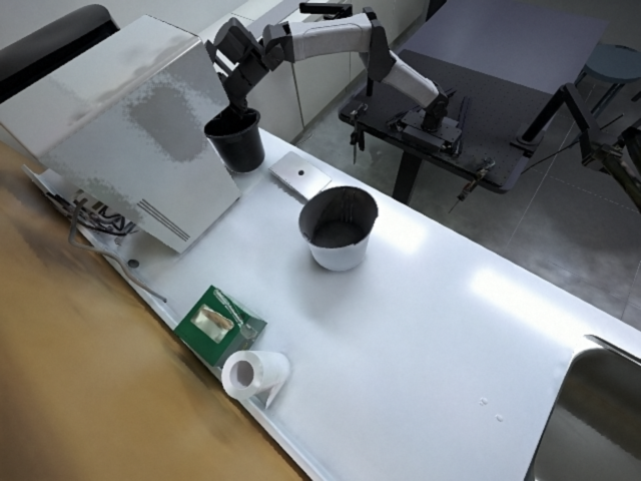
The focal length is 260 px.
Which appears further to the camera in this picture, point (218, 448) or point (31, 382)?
point (218, 448)

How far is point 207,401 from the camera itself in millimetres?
459

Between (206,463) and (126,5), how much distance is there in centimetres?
175.5

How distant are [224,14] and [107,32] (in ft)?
3.937

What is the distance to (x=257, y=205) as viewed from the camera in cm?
75.9

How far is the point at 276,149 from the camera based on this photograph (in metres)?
0.849

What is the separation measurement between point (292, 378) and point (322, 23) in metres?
0.785

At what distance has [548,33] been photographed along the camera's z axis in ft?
3.706

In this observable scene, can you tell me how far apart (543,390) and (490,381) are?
0.096m

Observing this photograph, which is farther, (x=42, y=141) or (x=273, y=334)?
(x=273, y=334)

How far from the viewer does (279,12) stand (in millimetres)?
1472

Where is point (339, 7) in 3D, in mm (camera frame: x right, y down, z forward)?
(62, -776, 858)

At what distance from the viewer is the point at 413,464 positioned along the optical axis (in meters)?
0.476

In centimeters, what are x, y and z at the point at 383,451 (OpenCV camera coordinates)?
(11.9, 40.0, 48.8)

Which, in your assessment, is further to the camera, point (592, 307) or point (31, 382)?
point (592, 307)

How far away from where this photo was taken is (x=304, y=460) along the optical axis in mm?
454

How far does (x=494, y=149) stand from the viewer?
0.872 meters

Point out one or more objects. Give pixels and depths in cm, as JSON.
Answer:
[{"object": "white paper roll", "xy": [242, 373], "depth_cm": 42.1}, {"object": "grey bin", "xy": [350, 226], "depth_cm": 69.0}, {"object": "green tissue box", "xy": [210, 338], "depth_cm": 49.4}, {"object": "water dispenser", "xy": [107, 108], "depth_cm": 40.6}]
